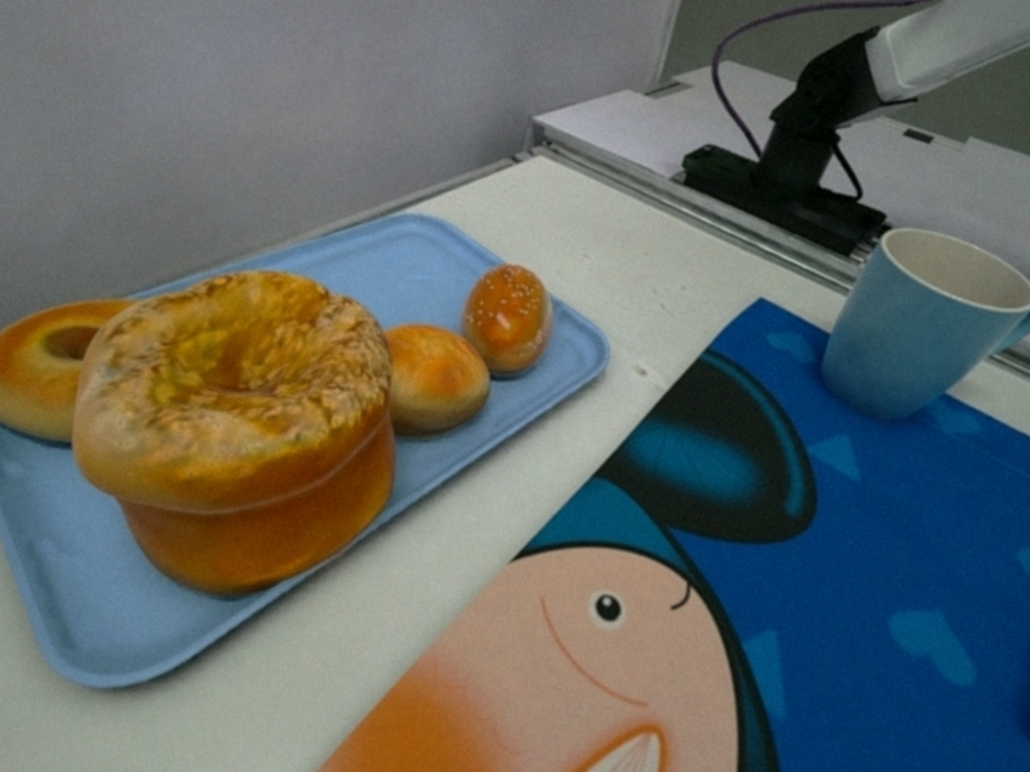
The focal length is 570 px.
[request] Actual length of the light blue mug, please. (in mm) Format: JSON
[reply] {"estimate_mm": 121}
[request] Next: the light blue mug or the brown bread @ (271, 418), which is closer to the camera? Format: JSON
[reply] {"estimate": "brown bread"}
